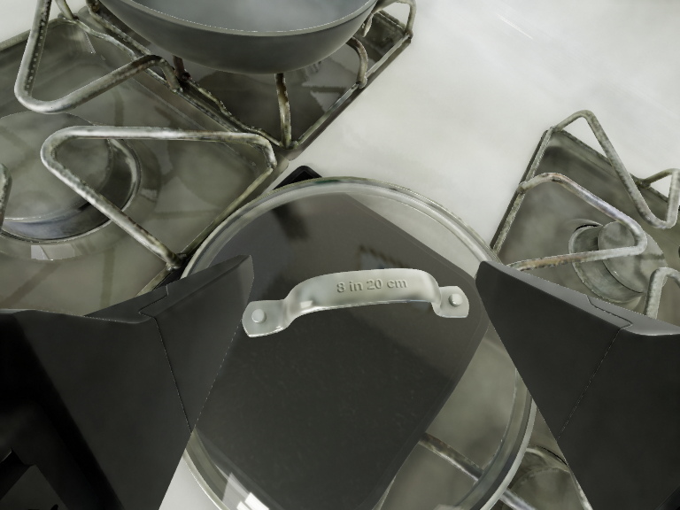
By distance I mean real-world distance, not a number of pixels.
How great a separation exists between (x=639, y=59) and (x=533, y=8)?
11.6 centimetres

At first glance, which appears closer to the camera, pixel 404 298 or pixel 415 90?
pixel 404 298

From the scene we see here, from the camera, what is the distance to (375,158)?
25.0 cm

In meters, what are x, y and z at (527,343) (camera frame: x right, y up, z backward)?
(0.055, -0.026, -0.085)

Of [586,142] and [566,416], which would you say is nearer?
[566,416]

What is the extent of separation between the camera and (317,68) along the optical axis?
0.299 metres

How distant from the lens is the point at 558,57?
1.046 ft

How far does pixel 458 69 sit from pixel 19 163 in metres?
0.378

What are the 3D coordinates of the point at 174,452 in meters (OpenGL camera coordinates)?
(-0.039, -0.047, -0.069)

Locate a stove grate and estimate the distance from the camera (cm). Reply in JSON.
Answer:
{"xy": [285, 118], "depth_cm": 20.8}

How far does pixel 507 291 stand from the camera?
0.093 meters

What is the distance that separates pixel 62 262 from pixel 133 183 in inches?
2.71

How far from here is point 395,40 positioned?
0.315 meters

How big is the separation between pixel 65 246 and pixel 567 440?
271 millimetres

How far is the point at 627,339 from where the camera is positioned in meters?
0.059

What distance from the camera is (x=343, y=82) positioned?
301 millimetres

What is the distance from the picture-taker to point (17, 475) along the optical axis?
3.8cm

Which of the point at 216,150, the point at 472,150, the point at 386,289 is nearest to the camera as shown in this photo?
the point at 386,289
